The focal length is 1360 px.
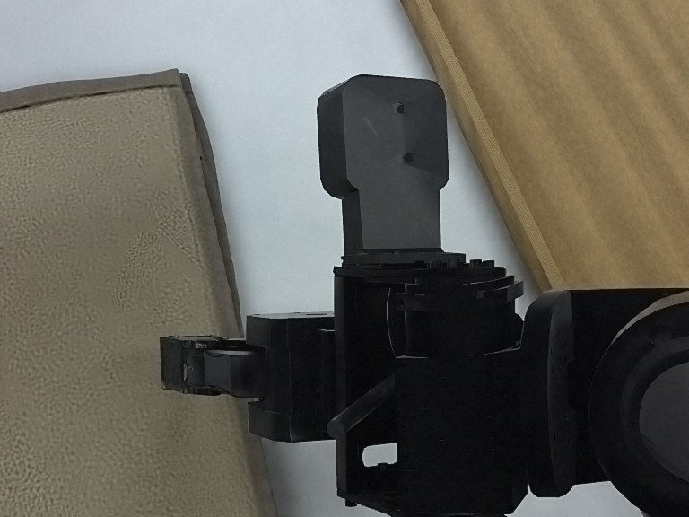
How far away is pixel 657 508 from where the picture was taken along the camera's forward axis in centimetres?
44.5

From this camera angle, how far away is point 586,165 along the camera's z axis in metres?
0.848

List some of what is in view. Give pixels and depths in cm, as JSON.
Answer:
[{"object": "wooden tray wall", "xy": [502, 172], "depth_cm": 82.0}]

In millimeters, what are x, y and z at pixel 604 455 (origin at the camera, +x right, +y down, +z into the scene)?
(87, 66, 454)

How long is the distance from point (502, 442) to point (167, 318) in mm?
318

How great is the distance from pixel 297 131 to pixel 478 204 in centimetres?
12.3

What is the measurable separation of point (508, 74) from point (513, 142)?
52mm

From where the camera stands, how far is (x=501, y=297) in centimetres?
49.3

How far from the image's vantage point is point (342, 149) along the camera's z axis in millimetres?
551

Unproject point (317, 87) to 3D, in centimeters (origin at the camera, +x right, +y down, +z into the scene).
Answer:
(-1.8, -11.0, 87.1)

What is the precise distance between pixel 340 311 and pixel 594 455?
0.388ft

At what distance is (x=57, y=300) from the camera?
0.764 m

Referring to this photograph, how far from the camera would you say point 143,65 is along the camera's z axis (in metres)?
0.869

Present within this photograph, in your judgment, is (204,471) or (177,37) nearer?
(204,471)

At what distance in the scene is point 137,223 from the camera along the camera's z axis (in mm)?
789

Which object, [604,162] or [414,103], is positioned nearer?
[414,103]

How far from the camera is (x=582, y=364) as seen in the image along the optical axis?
548 millimetres

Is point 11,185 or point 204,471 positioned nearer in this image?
point 204,471
